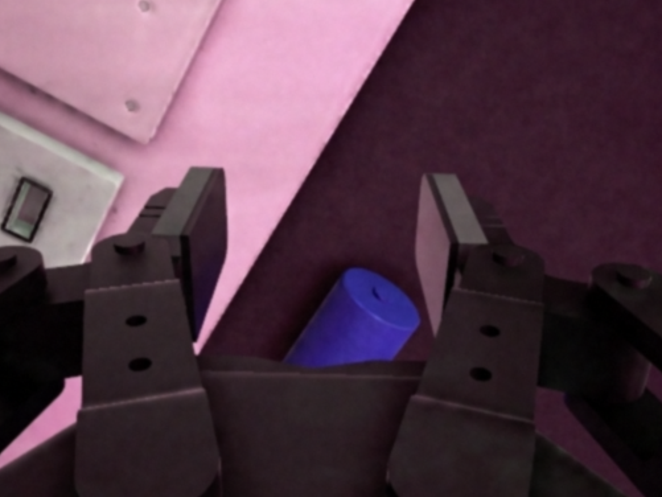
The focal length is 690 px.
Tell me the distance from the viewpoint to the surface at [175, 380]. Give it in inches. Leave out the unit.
2.9
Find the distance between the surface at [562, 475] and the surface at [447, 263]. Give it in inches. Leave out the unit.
2.1
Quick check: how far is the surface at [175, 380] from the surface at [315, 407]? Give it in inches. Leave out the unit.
0.6
